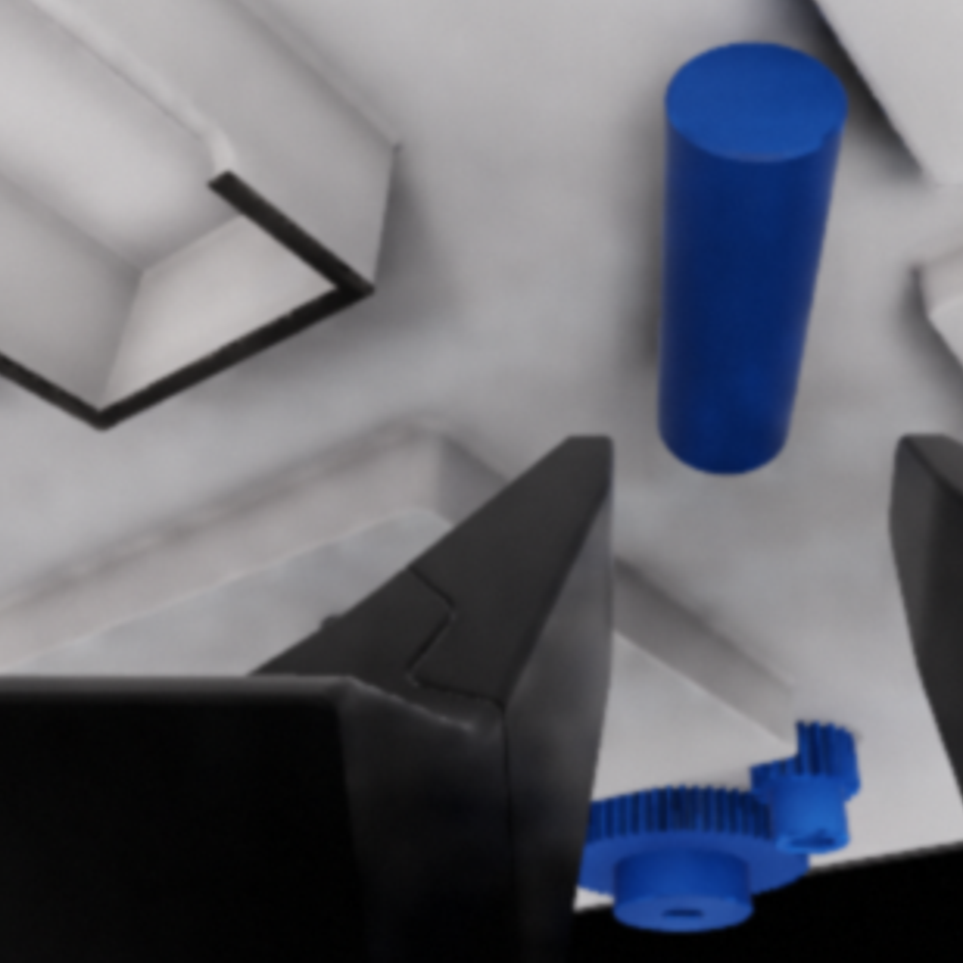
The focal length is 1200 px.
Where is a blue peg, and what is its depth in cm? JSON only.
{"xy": [790, 123], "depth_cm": 10.3}
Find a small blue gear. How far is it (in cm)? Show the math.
Pixel: (814, 824)
Opposite edges: (804, 719), (804, 853)
Size in pixels = 853 - 719 = 134 px
Actual size ≈ 2.7 cm
Depth = focal length × actual size / size in pixels = 1200 × 2.7 / 134 = 24.2 cm
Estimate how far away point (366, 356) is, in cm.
14.9
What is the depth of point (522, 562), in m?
0.077
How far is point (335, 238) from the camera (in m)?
0.106
